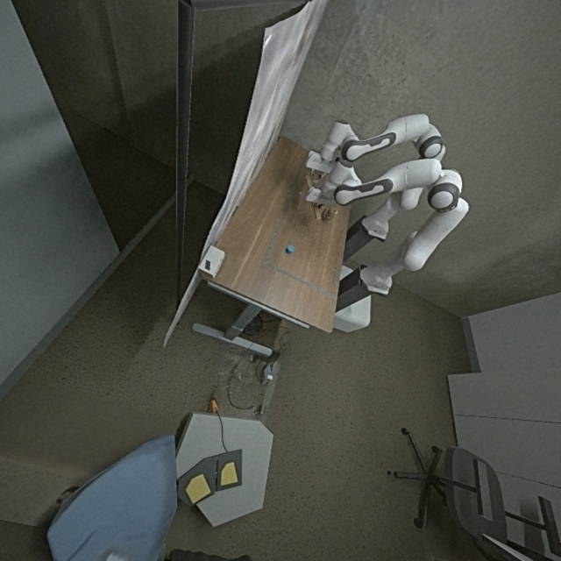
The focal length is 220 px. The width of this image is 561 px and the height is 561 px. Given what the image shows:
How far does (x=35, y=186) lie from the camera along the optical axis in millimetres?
851

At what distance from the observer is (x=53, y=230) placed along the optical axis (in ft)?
3.334

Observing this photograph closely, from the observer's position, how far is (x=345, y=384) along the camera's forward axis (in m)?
1.972

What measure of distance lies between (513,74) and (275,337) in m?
2.252

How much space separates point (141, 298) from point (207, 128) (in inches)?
59.68

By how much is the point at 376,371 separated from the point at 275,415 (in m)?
1.134

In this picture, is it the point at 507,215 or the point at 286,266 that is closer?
the point at 286,266

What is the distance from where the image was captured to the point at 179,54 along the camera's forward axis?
1.068ft

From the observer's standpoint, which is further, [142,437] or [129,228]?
[129,228]

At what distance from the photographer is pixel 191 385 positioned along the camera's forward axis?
1517 mm

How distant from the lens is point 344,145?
3.529 ft

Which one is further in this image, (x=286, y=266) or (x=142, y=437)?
(x=142, y=437)

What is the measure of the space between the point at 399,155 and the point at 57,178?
2.093 meters

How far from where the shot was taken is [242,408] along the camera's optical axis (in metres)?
1.576

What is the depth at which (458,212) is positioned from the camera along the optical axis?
2.913 ft

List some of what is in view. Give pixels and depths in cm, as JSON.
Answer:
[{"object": "white box", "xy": [215, 256], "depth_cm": 101.3}]

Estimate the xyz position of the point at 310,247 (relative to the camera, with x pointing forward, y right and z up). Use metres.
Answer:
(1.339, 0.188, 0.204)

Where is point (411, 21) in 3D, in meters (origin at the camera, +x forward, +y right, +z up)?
(1.160, 0.704, 1.392)
